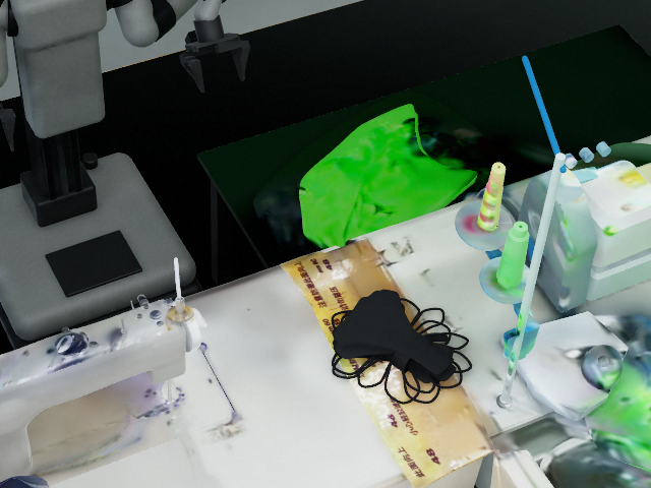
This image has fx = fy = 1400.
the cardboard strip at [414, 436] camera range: 8.2 feet.
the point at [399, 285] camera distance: 9.0 feet.
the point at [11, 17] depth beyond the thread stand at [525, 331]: 1.5 feet.
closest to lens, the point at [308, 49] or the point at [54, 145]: The point at [54, 145].
